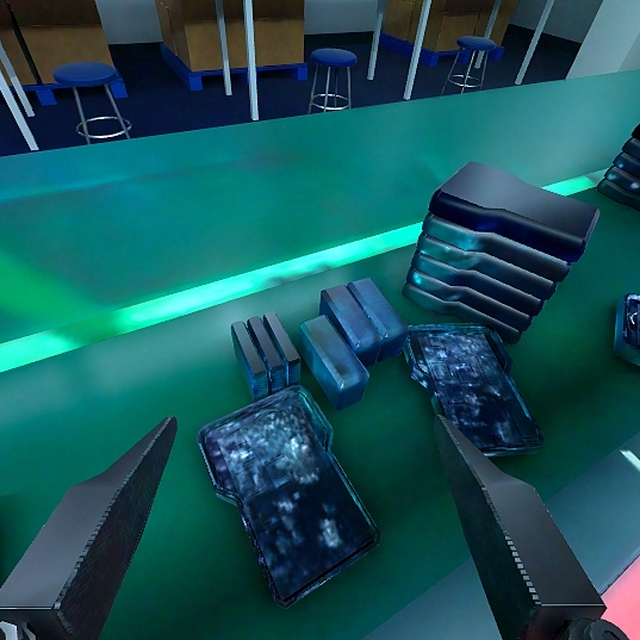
| depth to the battery pack at pixel column 346, row 370 | 0.329 meters |
| distance from camera to the shell at pixel column 521, row 322 | 0.398 meters |
| point-to-point distance the dark circuit board at pixel column 486, row 397–pixel column 232, row 497 | 0.245 meters |
| distance from camera to pixel column 232, row 497 | 0.275 meters |
| the shell at pixel column 521, row 322 to the battery pack at pixel column 346, row 370 dist | 0.209 meters |
